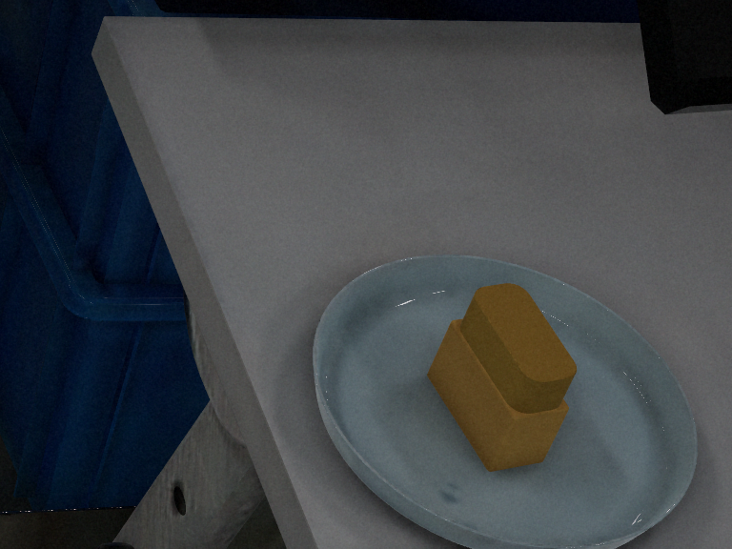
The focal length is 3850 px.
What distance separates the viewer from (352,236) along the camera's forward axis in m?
1.83

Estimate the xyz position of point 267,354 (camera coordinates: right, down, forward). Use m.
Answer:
(-0.045, 0.036, 1.757)

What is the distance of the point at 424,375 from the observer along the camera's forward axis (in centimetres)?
177.4

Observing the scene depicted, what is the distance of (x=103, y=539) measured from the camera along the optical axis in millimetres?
2157

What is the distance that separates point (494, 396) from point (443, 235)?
14.7 centimetres

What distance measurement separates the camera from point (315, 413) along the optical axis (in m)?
1.74

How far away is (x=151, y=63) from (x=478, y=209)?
0.575 feet

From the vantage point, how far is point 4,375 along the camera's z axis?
2240mm

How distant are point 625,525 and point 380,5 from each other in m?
0.76

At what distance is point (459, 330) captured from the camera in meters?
1.75

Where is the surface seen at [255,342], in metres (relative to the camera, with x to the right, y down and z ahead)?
(-0.050, 0.031, 1.760)

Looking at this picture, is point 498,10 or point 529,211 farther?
point 498,10

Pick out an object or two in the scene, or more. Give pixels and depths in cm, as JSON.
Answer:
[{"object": "yellow block", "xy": [513, 379], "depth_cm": 171.5}]

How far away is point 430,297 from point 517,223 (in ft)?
0.28

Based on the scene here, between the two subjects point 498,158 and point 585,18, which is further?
point 585,18

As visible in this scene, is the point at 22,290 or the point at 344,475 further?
the point at 22,290

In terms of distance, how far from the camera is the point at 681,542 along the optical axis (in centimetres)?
175.1

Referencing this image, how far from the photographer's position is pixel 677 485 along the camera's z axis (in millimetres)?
1757
